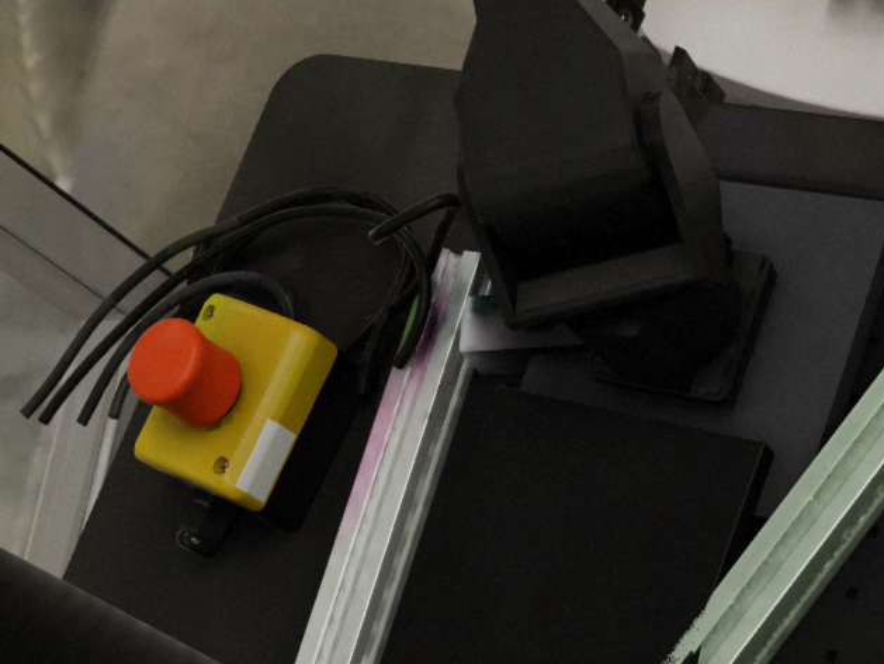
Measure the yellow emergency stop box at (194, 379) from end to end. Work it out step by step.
Actual span ≈ 4.9 cm
Edge pixels: (137, 341), (232, 405)
Span in the image = √((232 − 137)² + (405 − 341)²) = 115 px
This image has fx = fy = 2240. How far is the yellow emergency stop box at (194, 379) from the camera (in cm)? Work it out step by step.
Distance = focal length × actual span / span in the image = 2240 × 4.9 / 115 = 95.4 cm
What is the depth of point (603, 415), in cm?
91.7
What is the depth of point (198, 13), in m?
2.436
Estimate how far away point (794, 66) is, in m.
1.189
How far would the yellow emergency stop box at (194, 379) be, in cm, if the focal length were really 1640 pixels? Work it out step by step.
Distance = focal length × actual span / span in the image = 1640 × 4.9 / 115 = 69.9 cm
